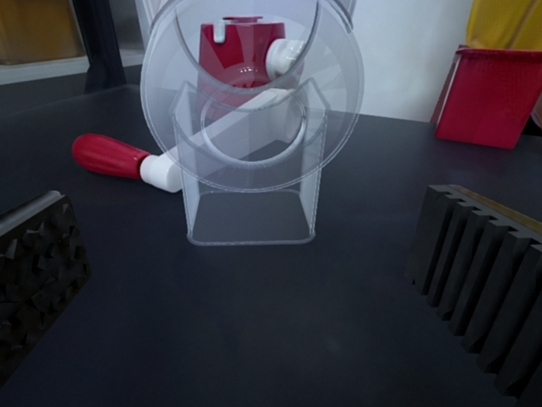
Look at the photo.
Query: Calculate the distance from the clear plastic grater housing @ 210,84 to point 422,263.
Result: 0.069 m.
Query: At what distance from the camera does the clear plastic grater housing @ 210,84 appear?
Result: 0.080 m.
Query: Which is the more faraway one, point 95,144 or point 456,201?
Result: Point 95,144.
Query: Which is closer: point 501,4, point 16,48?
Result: Point 501,4.
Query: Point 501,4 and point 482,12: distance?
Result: 0.014 m.
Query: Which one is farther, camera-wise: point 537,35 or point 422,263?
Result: Point 537,35.
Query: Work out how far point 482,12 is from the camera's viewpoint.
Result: 0.295 m.
